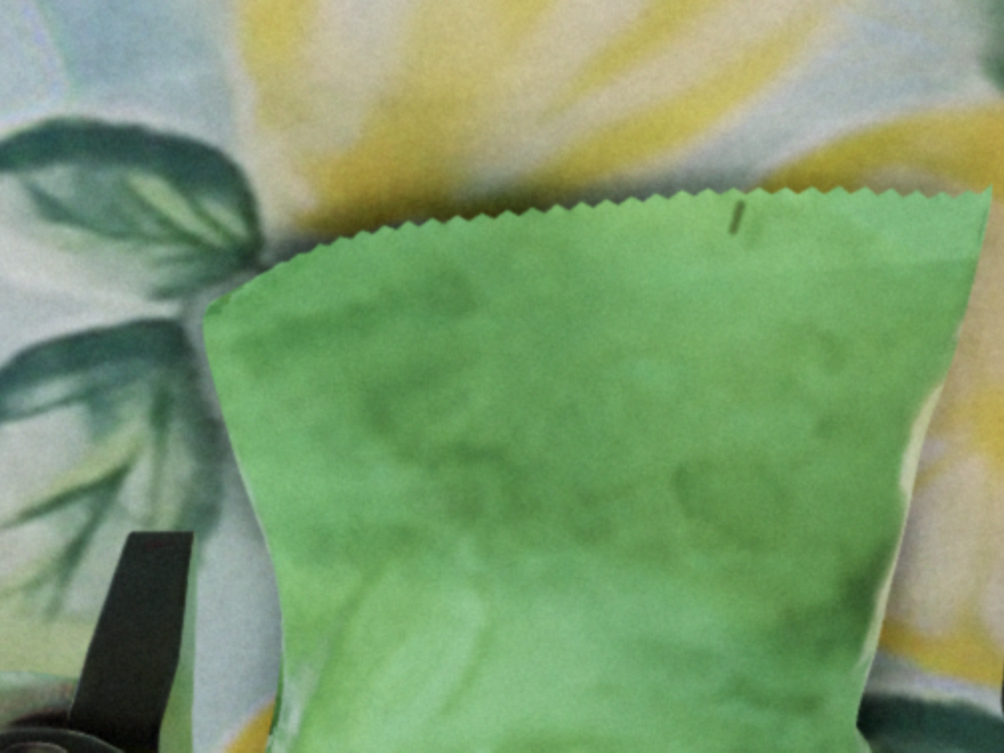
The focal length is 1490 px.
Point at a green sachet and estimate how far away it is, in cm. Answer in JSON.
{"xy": [727, 486], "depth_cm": 16.9}
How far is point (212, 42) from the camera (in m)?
0.17
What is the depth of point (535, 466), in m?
0.17
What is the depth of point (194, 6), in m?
0.17
